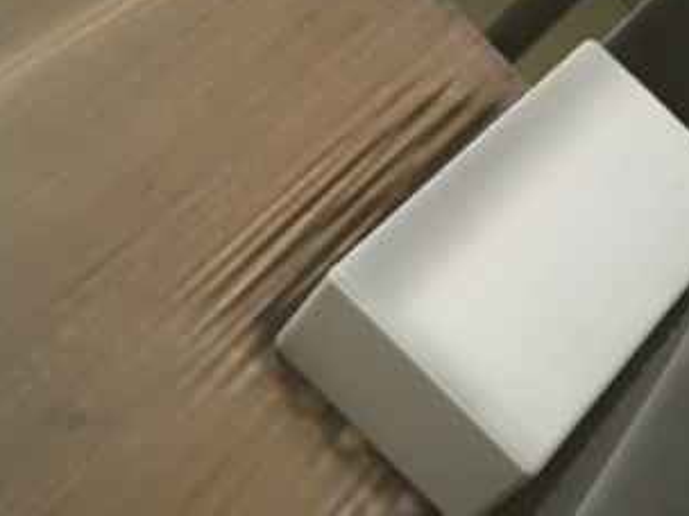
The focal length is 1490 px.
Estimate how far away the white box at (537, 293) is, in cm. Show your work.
Real size ~ 7.4 cm
Edges: (427, 183), (618, 374)
Size in pixels = sqrt((618 - 427)**2 + (374 - 183)**2) = 270 px
Depth = focal length * real size / size in pixels = 1490 * 7.4 / 270 = 40.8 cm
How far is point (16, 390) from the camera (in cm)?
37.3
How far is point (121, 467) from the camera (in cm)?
37.8
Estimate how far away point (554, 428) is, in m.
0.389
